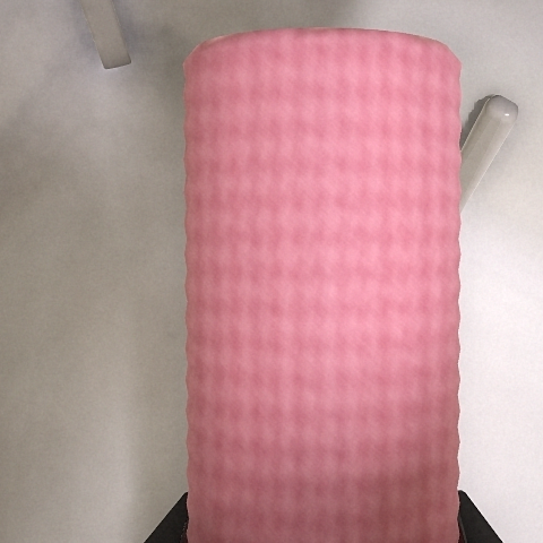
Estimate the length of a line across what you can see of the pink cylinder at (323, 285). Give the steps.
Real size ≈ 2.2 cm
Edges: (184, 285), (460, 285)
Size in pixels = 460 - 184 = 276 px
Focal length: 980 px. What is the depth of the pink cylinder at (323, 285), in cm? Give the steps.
Depth = focal length × real size / size in pixels = 980 × 2.2 / 276 = 7.8 cm
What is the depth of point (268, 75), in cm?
7.3
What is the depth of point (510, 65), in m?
0.112
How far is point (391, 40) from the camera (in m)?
0.074
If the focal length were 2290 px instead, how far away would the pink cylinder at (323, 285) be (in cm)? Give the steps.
Depth = focal length × real size / size in pixels = 2290 × 2.2 / 276 = 18.3 cm
